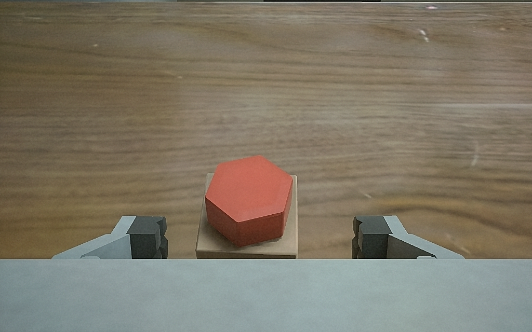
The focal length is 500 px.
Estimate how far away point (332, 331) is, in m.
0.10
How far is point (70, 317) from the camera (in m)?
0.10
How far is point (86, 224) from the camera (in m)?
0.22
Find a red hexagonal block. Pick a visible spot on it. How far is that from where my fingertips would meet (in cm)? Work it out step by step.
Where the fingertips would meet: pixel (259, 232), depth ≈ 17.9 cm
Red hexagonal block: pixel (234, 205), depth ≈ 13.7 cm
Forward = object depth - fingertip depth = 13.7 - 17.9 = -4.2 cm
Right of the fingertips ≈ -0.7 cm
Down from the fingertips ≈ -1.3 cm
Straight-line distance = √(forward² + right² + down²) = √((-4.2)² + (-0.7)² + (-1.3)²) = 4.5 cm
